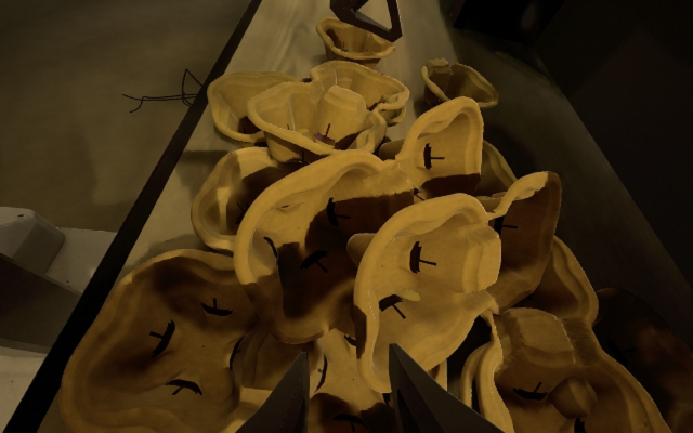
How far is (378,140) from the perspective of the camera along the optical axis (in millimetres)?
219

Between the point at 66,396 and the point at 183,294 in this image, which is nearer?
the point at 66,396

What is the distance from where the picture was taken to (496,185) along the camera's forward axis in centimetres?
31.1

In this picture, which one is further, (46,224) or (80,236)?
(80,236)

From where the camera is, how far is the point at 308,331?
168 millimetres

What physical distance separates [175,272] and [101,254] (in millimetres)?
746

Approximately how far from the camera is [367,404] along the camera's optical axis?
0.200 meters

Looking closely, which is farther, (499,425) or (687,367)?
(687,367)

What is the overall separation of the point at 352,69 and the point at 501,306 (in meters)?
0.309

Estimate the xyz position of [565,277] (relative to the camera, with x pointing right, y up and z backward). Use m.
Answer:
(0.184, -0.051, -0.231)

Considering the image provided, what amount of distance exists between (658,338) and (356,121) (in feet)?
1.060

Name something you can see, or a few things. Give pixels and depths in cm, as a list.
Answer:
- tan cup carrier [349,121]: 26.4 cm

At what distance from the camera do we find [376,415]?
19.8cm

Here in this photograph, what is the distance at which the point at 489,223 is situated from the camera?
0.837 ft

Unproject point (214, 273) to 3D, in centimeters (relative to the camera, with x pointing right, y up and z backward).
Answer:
(-9.1, -3.9, -19.0)

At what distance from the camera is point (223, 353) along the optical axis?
20.0cm

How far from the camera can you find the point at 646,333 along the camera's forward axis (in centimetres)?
23.9

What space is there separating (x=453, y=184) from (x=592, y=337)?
15.2 cm
